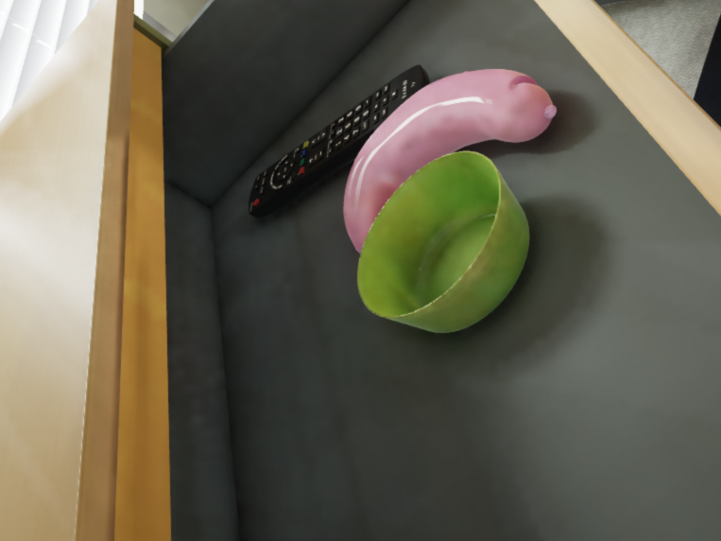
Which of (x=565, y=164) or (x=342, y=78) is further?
(x=342, y=78)

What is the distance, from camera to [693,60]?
4.354 ft

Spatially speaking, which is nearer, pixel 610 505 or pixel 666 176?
pixel 610 505

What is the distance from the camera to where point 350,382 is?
637mm

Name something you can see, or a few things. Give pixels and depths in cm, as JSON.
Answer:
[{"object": "green bowl", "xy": [464, 200], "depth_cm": 62.3}]

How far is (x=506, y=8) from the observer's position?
0.731 meters

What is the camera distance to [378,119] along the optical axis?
0.748 metres

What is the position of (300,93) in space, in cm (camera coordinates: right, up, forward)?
(-5.9, 17.3, 90.3)

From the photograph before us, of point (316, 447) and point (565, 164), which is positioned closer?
point (565, 164)

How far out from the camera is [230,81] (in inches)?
34.72

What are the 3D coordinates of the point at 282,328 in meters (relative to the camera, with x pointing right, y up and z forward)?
(-0.063, -0.046, 0.740)

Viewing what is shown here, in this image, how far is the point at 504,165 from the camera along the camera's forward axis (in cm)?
63.1

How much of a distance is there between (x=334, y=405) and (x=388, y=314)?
0.292 ft

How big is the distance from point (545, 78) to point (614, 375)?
10.11 inches

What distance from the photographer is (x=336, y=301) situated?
0.701 metres

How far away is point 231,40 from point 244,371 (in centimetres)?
31.4

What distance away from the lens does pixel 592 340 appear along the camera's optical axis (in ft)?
1.623

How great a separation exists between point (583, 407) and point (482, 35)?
369 mm
